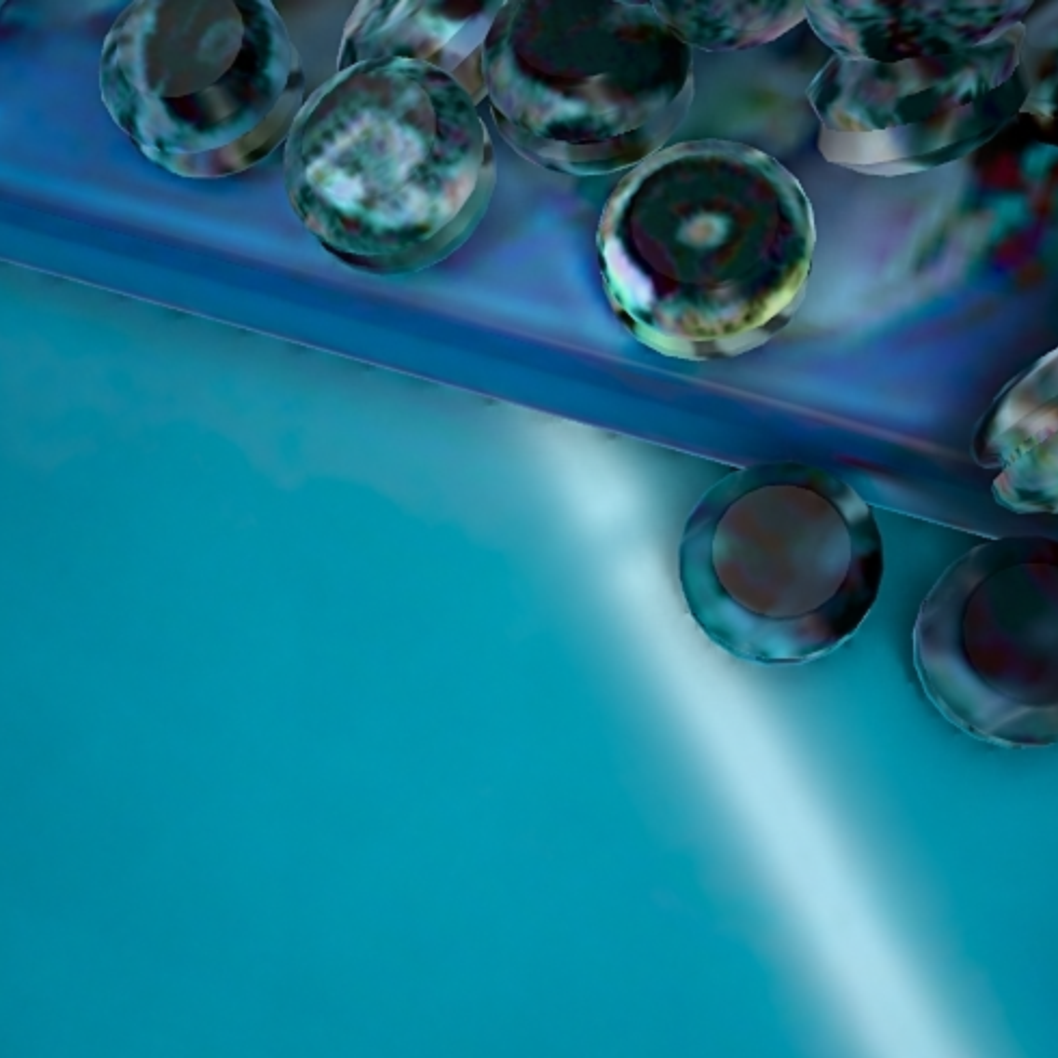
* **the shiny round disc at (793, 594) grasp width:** 2.2 centimetres.
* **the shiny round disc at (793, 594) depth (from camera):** 12.2 centimetres.
